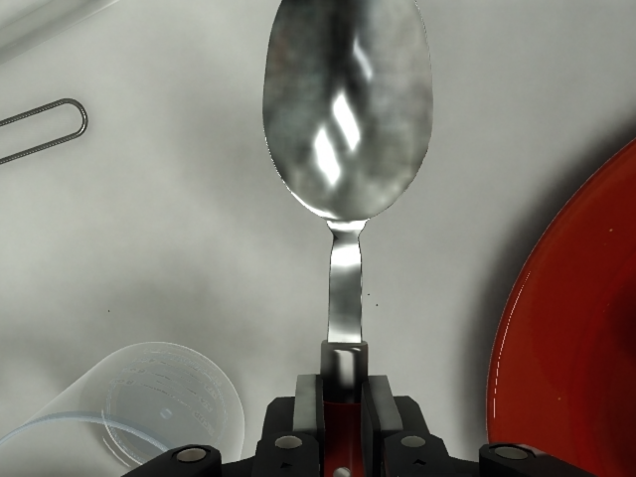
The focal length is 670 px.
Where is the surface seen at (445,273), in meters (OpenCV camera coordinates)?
(0.052, 0.014, 0.273)

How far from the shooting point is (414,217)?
10.58 inches

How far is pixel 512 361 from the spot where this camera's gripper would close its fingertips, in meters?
0.102

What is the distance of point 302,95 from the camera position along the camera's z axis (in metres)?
0.158

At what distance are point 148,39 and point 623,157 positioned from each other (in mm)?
183

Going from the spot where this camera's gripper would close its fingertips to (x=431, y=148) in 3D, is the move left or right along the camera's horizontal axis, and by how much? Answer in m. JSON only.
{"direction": "right", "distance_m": 0.038}

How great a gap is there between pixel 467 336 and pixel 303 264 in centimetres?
7.5

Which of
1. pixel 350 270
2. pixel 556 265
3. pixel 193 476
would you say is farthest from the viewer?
pixel 556 265

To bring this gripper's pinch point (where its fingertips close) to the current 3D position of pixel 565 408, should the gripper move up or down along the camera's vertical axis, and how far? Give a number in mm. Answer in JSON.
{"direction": "down", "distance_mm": 23}

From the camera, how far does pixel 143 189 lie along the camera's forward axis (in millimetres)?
273

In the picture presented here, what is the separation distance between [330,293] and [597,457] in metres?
0.177

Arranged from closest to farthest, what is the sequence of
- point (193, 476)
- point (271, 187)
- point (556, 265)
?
point (193, 476)
point (556, 265)
point (271, 187)

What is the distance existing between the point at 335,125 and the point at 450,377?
0.510 ft

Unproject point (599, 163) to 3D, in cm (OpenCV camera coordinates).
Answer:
(11.0, -2.9, 26.0)

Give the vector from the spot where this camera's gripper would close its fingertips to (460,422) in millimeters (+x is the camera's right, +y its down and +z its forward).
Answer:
(54, 34, 108)

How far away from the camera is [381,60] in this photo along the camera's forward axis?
0.153 metres

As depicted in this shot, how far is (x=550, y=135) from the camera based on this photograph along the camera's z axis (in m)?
0.259

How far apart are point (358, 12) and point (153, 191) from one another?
0.151 metres

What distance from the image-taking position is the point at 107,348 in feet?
0.945

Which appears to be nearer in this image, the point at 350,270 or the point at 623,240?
the point at 350,270

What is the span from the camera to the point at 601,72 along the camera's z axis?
0.254 metres

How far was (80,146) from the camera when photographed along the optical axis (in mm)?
271

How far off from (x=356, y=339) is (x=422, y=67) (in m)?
0.068

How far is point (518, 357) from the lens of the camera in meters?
0.255

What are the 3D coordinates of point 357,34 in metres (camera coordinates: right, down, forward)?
(0.009, -0.046, 0.151)

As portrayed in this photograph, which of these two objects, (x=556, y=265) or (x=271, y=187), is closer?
(x=556, y=265)

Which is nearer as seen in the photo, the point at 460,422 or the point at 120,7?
the point at 120,7
